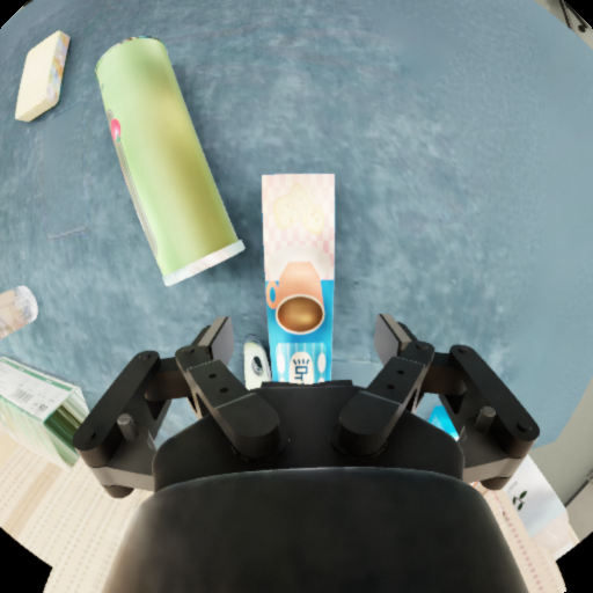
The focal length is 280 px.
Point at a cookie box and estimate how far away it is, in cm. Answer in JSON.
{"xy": [300, 265], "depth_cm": 20.2}
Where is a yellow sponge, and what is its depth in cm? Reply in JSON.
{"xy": [50, 104], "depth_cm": 17.4}
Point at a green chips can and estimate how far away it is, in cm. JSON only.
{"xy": [174, 180], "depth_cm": 16.4}
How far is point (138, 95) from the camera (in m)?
0.14
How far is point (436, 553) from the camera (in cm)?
1.7
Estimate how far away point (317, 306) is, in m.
0.21
